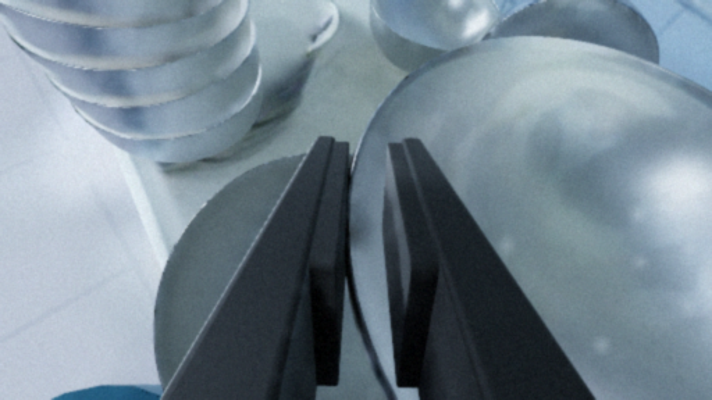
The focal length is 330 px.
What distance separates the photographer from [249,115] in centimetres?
22.0

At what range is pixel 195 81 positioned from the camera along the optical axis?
17.0cm

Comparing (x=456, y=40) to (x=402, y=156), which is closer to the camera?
(x=402, y=156)

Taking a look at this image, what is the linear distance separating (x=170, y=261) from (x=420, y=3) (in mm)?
331

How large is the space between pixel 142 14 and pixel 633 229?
0.195 m

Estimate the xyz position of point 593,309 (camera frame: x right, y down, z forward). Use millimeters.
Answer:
(72, 33, 101)

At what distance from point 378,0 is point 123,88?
235 mm

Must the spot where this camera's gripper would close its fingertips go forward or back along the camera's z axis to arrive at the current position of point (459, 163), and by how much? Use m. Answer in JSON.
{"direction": "forward", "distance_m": 0.030}

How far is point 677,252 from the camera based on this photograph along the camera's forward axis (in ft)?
0.320

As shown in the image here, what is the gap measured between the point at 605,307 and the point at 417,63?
0.227 metres

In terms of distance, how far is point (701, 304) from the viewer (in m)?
0.090

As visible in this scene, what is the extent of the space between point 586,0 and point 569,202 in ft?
0.578

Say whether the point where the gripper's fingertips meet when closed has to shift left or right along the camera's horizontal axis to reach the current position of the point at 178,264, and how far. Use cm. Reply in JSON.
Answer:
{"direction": "left", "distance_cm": 6.3}

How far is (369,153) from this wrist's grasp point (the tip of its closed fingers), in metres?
0.008

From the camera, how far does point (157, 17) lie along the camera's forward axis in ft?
0.456

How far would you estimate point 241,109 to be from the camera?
0.678 feet

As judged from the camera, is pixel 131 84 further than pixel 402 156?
Yes

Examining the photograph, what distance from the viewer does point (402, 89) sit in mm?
80

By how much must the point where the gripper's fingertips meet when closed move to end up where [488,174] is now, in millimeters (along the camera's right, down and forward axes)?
(42, -6, 34)

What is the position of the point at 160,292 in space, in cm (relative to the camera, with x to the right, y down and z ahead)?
(-6.0, 2.8, 10.3)

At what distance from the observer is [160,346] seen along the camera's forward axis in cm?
9.8

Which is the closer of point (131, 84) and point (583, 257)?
point (583, 257)

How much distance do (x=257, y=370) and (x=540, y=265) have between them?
109mm

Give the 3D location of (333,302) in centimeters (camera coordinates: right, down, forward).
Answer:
(-0.3, 1.2, 3.8)

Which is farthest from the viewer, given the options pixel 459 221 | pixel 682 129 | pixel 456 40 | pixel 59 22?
pixel 456 40

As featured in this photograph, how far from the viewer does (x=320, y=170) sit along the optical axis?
5.6 cm

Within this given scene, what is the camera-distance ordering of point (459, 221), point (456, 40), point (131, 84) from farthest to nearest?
point (456, 40), point (131, 84), point (459, 221)
